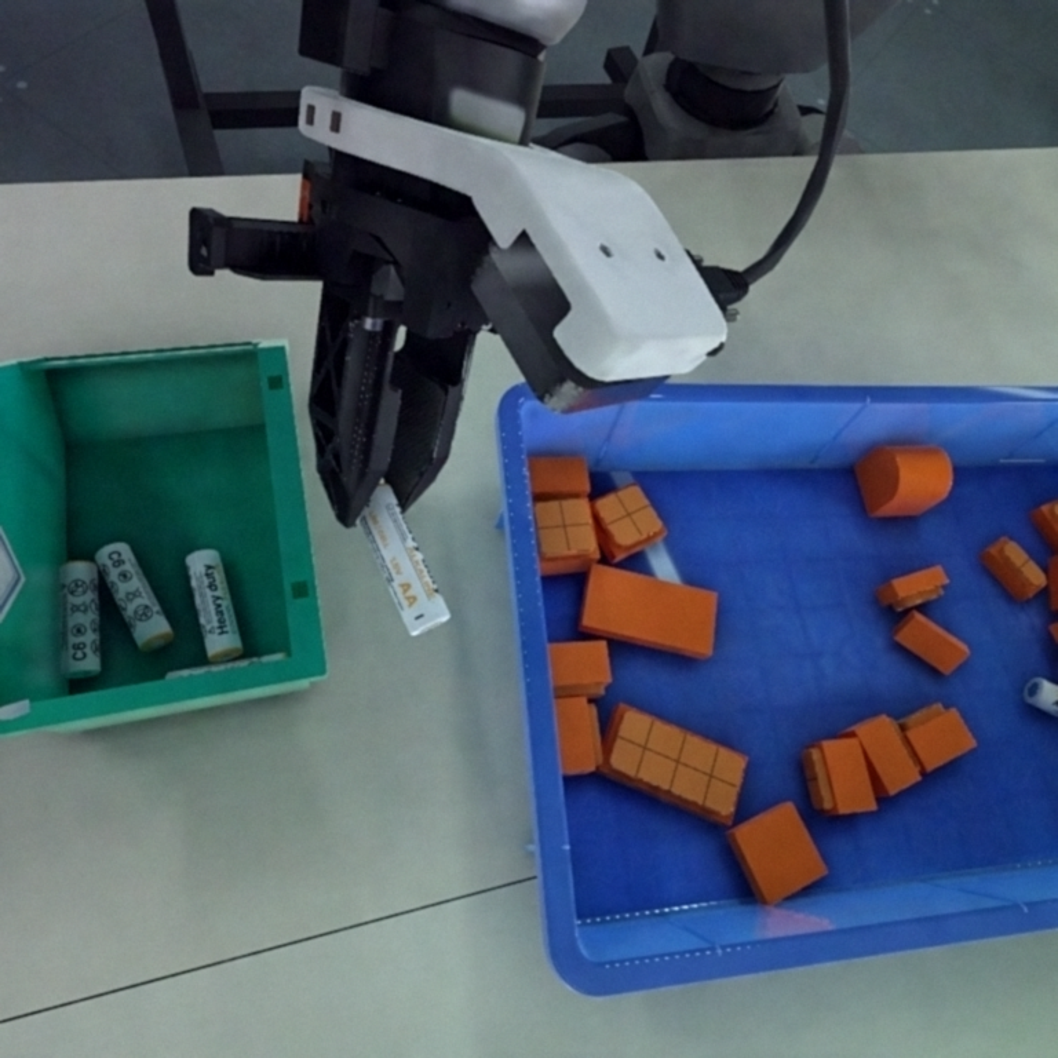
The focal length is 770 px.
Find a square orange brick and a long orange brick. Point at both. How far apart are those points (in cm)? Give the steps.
Square orange brick: at (777, 836), depth ≈ 33.7 cm
Long orange brick: at (667, 761), depth ≈ 34.1 cm
Offset in the image plane ≈ 5.7 cm
Depth offset = 34.1 - 33.7 = 0.4 cm
Total distance = √(offset in the image plane² + depth offset²) = √(5.7² + 0.4²) = 5.7 cm
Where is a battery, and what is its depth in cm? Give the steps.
Pixel: (408, 587)
Edges: (380, 567), (419, 549)
Size in pixels = √((419 - 380)² + (567 - 549)²) = 43 px
Real size ≈ 1.4 cm
Depth = focal length × real size / size in pixels = 770 × 1.4 / 43 = 25.1 cm
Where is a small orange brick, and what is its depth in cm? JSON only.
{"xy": [1027, 577], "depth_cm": 41.2}
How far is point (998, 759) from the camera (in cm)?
38.4
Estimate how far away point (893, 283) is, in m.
0.505
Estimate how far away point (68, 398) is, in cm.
36.1
